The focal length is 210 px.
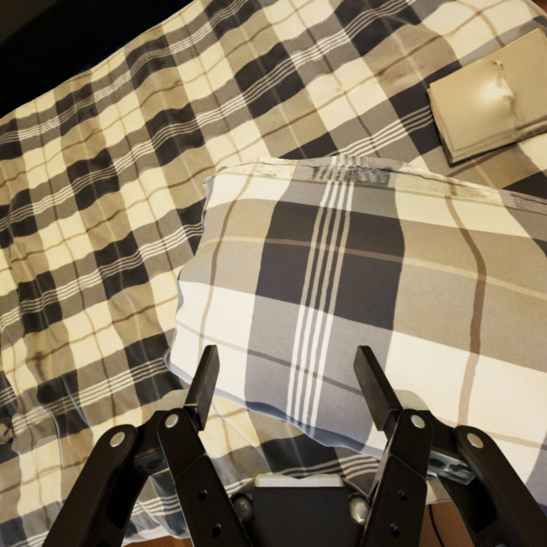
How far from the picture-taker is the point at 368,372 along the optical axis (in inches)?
4.41

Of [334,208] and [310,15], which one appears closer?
[334,208]

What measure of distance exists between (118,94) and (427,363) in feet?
3.502

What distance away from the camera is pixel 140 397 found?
0.551 m

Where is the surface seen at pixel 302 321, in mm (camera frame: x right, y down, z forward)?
(35, 57, 247)

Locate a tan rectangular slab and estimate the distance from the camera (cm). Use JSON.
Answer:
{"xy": [473, 108], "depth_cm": 43.1}

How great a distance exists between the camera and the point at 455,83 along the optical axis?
445 mm

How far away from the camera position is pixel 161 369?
1.771 feet

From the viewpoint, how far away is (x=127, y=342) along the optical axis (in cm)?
56.9

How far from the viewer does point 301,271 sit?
9.94 inches

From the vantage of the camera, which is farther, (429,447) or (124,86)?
(124,86)

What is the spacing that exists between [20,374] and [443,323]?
40.33 inches

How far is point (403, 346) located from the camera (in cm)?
21.3

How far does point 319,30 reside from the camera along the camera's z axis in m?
0.560

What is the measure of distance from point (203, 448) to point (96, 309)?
715 millimetres

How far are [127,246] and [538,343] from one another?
828mm

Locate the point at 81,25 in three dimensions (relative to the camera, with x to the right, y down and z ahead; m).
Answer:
(-0.929, -1.197, 1.005)

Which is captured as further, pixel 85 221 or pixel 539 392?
pixel 85 221
